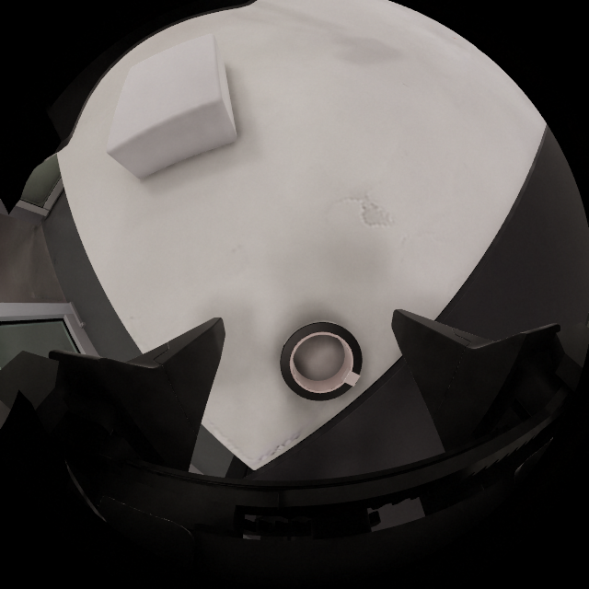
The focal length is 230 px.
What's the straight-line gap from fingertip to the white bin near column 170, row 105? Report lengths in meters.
0.189 m from the fingertips.
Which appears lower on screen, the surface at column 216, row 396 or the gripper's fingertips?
The surface at column 216, row 396 is lower in the photo.
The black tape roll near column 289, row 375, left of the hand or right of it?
It's left for the black tape roll near column 289, row 375.
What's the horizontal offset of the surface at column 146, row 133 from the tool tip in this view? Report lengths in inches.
Looks like 4.7 in left.
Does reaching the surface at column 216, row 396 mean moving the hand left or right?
Looks like left.
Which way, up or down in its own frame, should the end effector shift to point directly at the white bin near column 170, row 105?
Move up.
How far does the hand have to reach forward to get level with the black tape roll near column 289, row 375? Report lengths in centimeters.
About 1.5 cm along the axis.
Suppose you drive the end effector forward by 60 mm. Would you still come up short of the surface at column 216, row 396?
No.
